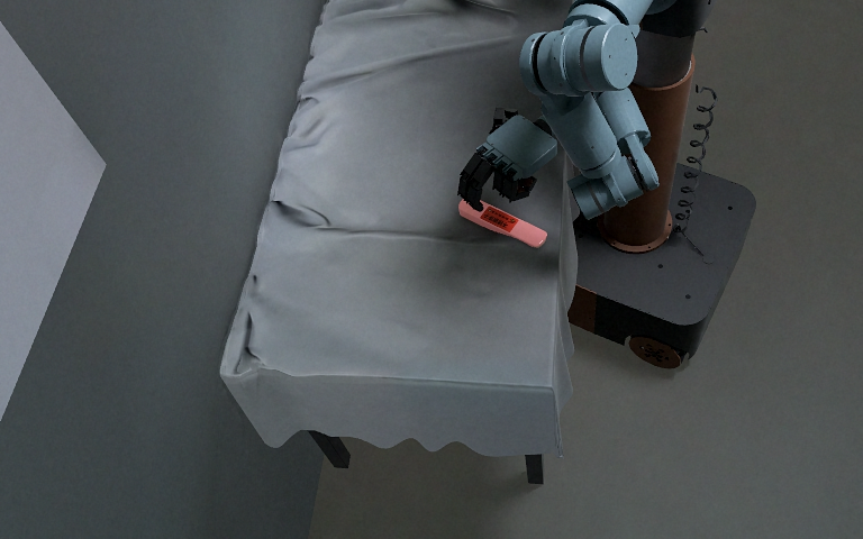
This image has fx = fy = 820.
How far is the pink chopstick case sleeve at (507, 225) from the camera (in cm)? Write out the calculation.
Actual size ≈ 19.3 cm
Endpoints: (459, 202), (542, 242)
Size in pixels = √((542 − 459)² + (242 − 202)²) = 92 px
Distance = focal length × actual size ÷ size in pixels = 820 × 19.3 ÷ 92 = 172.0 cm
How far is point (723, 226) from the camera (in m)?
2.121
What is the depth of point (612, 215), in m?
2.054
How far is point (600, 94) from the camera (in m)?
1.511
